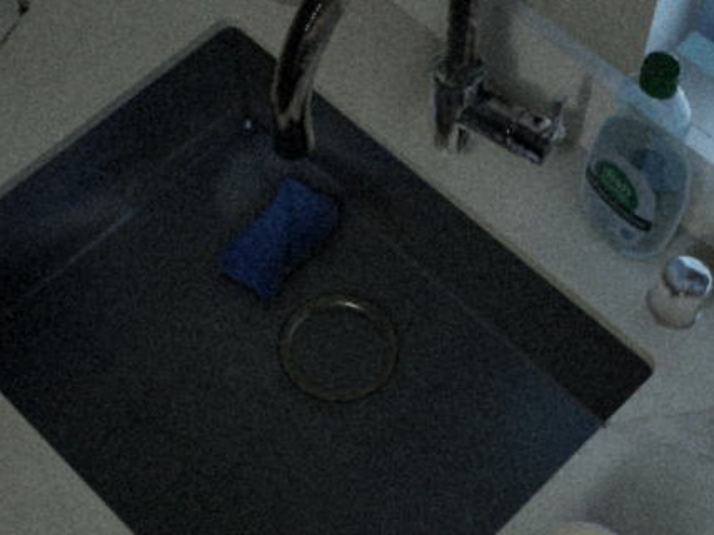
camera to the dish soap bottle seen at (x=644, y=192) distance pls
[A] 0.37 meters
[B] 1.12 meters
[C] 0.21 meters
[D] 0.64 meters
B

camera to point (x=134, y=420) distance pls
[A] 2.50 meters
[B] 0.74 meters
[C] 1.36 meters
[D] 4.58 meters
C

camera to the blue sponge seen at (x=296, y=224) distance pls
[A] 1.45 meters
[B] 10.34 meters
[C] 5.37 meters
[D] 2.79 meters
A

